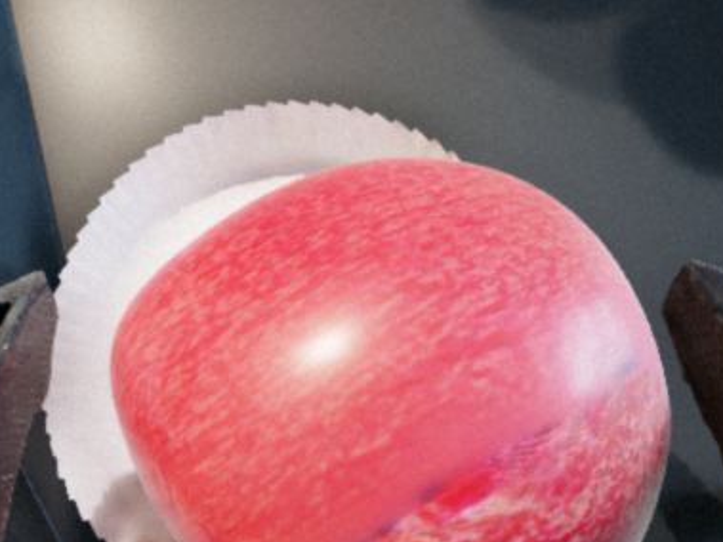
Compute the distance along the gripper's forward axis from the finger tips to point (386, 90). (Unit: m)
Approximately 0.069 m.
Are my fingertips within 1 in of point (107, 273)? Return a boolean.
False
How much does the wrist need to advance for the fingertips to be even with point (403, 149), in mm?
47 mm ahead.
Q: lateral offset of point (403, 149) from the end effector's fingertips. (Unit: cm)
Approximately 1.2 cm right.
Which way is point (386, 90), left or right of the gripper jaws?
Should be right.
